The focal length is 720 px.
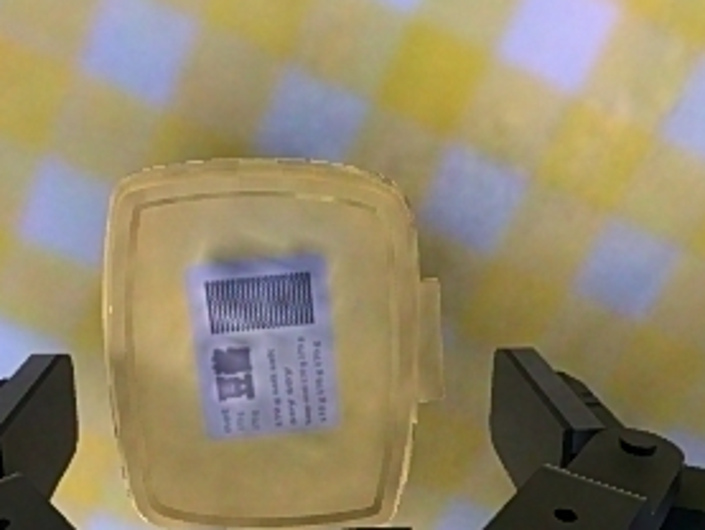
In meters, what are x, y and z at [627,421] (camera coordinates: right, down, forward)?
(0.090, 0.052, 0.248)

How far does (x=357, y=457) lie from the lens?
0.170m

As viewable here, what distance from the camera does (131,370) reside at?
0.517 feet

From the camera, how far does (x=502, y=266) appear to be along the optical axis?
229 mm

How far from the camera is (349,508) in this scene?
0.568ft

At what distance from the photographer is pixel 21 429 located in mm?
114

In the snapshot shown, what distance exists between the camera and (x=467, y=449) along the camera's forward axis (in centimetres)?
24.5

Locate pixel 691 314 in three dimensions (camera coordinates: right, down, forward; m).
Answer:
(0.107, 0.016, 0.240)

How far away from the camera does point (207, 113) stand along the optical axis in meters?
0.207

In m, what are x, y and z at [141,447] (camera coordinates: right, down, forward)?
(-0.049, 0.042, 0.163)

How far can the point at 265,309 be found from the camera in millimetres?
158

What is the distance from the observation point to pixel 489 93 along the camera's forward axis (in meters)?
0.214
